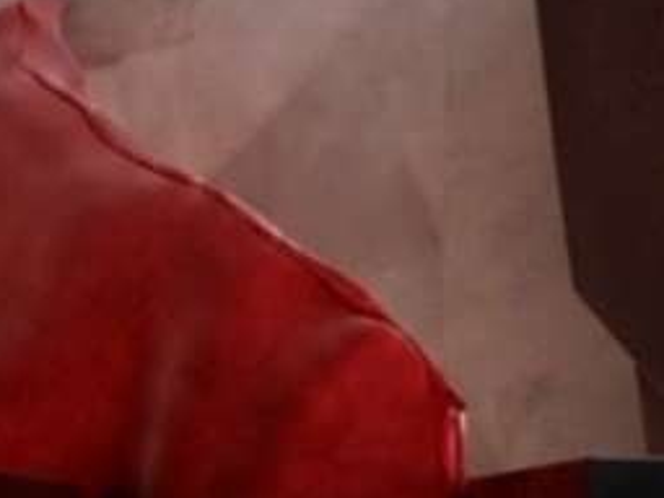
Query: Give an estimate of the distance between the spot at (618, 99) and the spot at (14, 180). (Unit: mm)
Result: About 251 millimeters
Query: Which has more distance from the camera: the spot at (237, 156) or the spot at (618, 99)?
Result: The spot at (237, 156)
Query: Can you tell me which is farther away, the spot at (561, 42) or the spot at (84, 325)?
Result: The spot at (561, 42)
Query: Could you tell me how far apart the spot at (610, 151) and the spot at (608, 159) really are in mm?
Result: About 7 millimeters
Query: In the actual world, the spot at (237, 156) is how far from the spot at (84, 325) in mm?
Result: About 488 millimeters
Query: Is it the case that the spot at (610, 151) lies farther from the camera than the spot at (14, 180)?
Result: Yes
